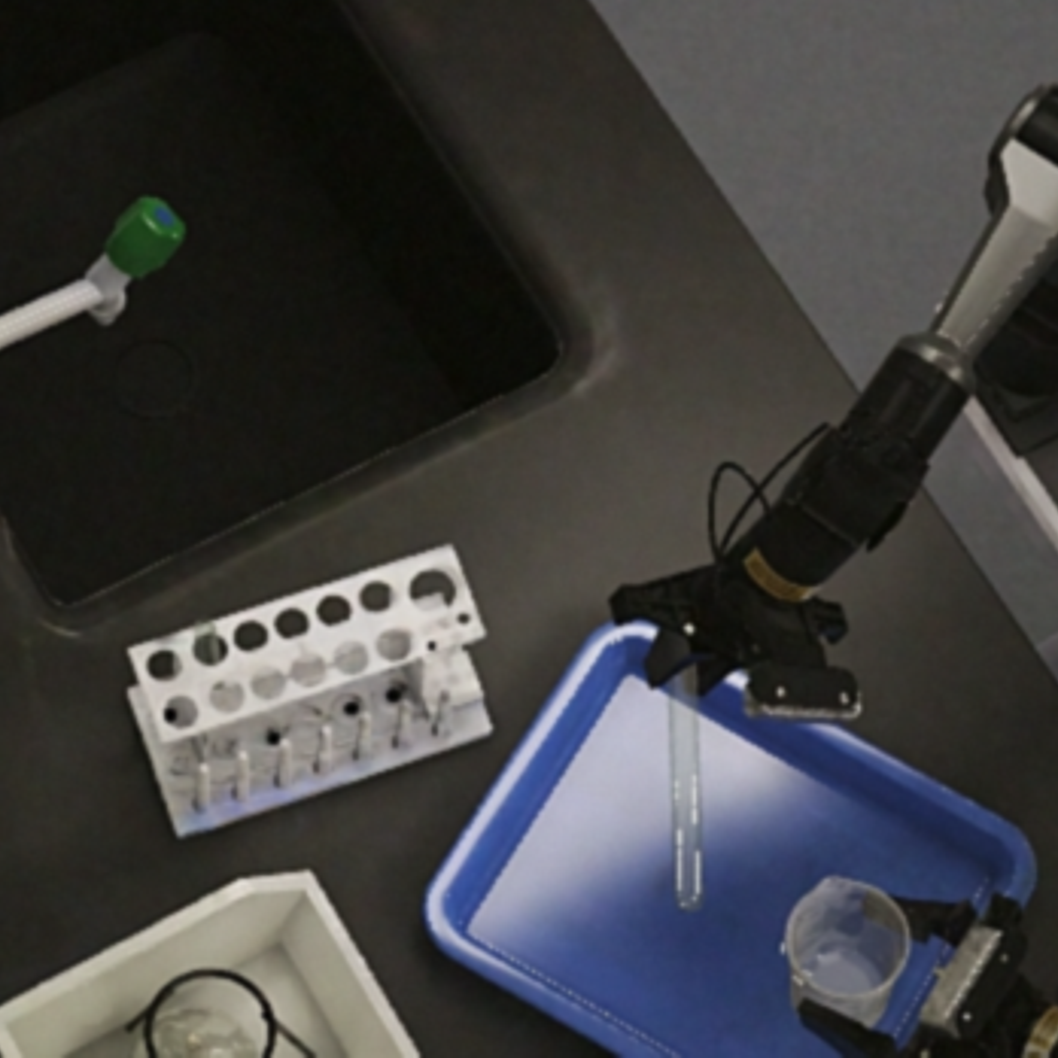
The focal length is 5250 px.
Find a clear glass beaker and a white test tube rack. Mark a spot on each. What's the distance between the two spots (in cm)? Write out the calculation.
Clear glass beaker: at (858, 947), depth ≈ 339.4 cm
White test tube rack: at (229, 773), depth ≈ 350.3 cm
Difference across the image ≈ 42.4 cm
Depth difference = 350.3 - 339.4 = 10.9 cm
Total distance = √(difference across the image² + depth difference²) = √(42.4² + 10.9²) = 43.8 cm
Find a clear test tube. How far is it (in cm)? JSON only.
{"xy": [685, 828], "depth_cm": 331.2}
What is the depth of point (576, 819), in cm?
350.5
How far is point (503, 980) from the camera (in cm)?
342.1
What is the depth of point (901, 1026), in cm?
345.3
